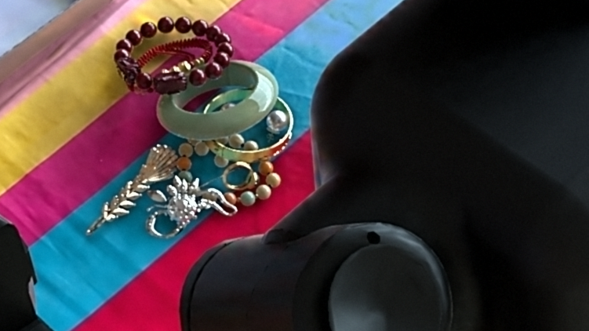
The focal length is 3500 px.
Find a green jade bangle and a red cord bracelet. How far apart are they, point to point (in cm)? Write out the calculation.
Green jade bangle: pixel (246, 116), depth ≈ 234.1 cm
Red cord bracelet: pixel (154, 53), depth ≈ 242.0 cm
Gap across the image ≈ 7.6 cm
Depth gap = 242.0 - 234.1 = 7.9 cm
Total distance = √(gap across the image² + depth gap²) = √(7.6² + 7.9²) = 11.0 cm
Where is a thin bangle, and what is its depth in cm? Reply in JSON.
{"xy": [243, 157], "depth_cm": 235.2}
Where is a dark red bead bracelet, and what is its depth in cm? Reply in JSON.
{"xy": [166, 85], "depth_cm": 236.6}
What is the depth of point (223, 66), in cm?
238.0
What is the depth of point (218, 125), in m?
2.339
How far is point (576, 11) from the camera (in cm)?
177.2
